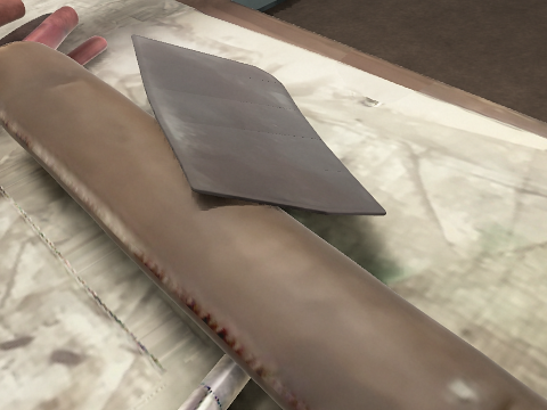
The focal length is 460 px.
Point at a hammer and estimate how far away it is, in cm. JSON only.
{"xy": [38, 93], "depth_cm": 15.4}
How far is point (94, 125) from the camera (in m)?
0.138
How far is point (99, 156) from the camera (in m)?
0.128
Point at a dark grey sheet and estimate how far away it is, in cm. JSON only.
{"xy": [264, 133], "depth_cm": 15.6}
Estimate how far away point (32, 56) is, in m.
0.173
